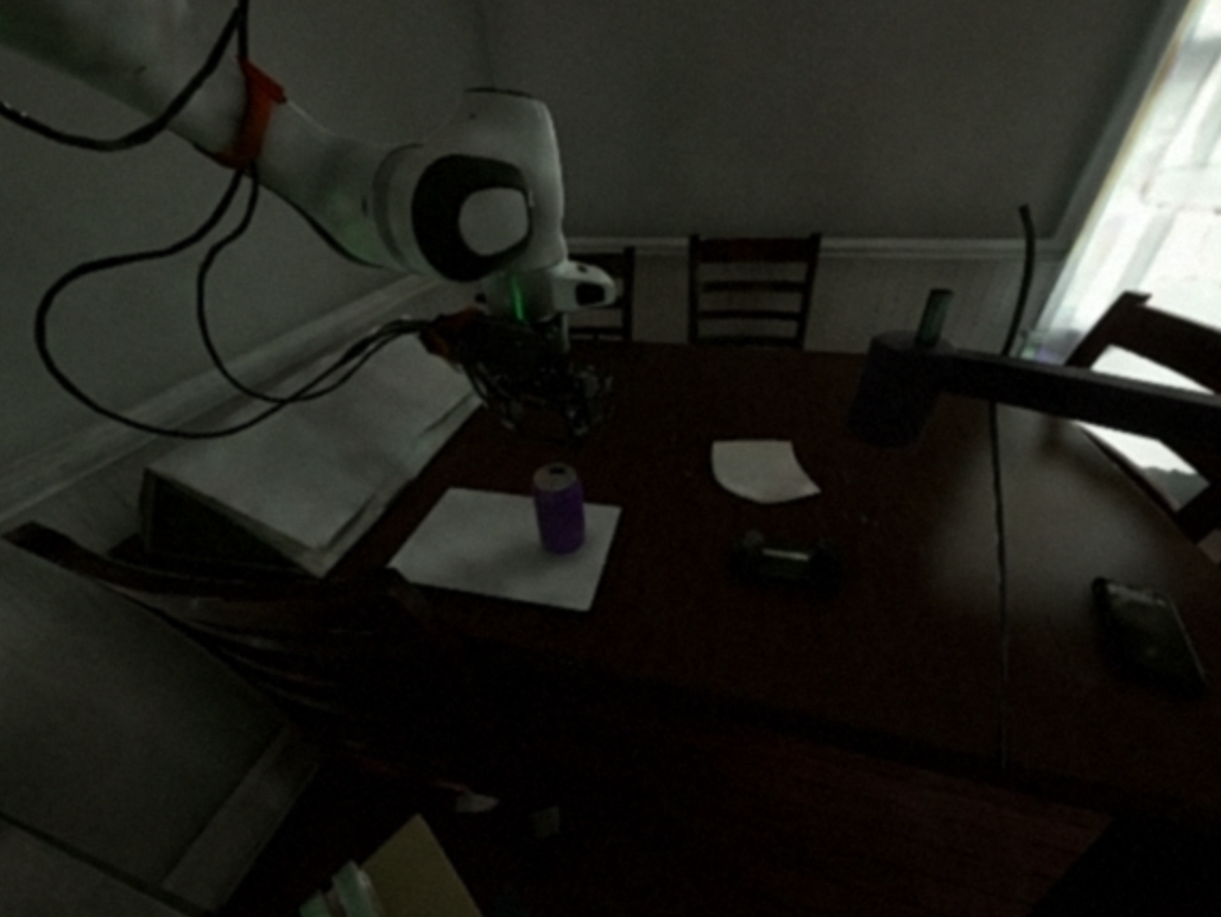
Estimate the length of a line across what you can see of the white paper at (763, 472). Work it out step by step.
True size ≈ 15.2 cm
Endpoints: (713, 472), (804, 472)
Size in the image = 804 - 713 = 91 px
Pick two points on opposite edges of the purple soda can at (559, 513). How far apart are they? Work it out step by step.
True size ≈ 12.5 cm
Endpoints: (554, 463), (563, 554)
Size in the image = sqrt((563 - 554)^2 + (554 - 463)^2) = 91 px
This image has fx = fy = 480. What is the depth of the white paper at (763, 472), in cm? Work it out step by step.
Distance from the camera = focal length * true size / size in the image = 480 * 15.2 / 91 = 80.2 cm
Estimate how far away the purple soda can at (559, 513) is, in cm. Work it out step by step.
Distance from the camera = focal length * true size / size in the image = 480 * 12.5 / 91 = 65.9 cm
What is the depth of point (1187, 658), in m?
0.50
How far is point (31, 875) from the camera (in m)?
0.69
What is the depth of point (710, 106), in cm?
149.3
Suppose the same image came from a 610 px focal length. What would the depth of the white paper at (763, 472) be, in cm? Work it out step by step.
Distance from the camera = focal length * true size / size in the image = 610 * 15.2 / 91 = 101.9 cm
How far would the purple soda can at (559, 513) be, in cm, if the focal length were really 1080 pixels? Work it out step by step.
Distance from the camera = focal length * true size / size in the image = 1080 * 12.5 / 91 = 148.4 cm
